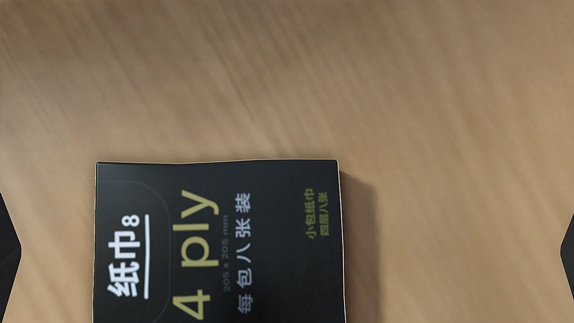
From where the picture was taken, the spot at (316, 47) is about 6.4 inches away.
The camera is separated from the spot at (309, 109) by 6.4 inches.
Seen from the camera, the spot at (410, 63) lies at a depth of 6.4 inches.
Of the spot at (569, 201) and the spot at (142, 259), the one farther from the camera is the spot at (569, 201).
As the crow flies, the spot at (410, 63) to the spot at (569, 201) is 2.4 inches.
